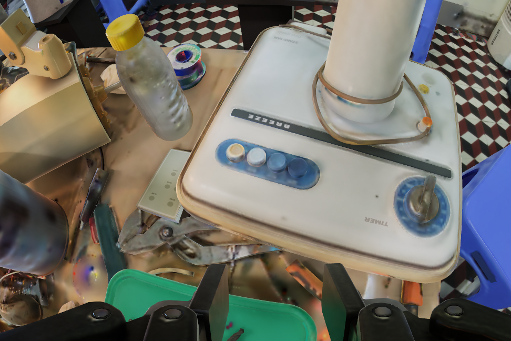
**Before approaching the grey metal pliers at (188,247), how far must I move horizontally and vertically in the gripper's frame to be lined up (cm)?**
Go 8.2 cm left and 4.1 cm down.

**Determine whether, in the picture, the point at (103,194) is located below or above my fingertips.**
The point at (103,194) appears above the fingertips in the picture.

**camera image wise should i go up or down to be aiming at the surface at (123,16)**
Up from the camera's view.

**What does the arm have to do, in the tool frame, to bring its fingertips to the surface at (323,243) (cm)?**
Move the gripper 4.1 cm right, 2.0 cm down and 11.1 cm forward.

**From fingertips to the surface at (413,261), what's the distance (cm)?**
Distance is 15.9 cm.

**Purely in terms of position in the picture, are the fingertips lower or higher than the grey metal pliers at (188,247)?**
The fingertips are lower in the picture.

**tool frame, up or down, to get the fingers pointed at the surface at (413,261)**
You'd move down.

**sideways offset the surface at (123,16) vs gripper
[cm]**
Roughly 12.8 cm left.

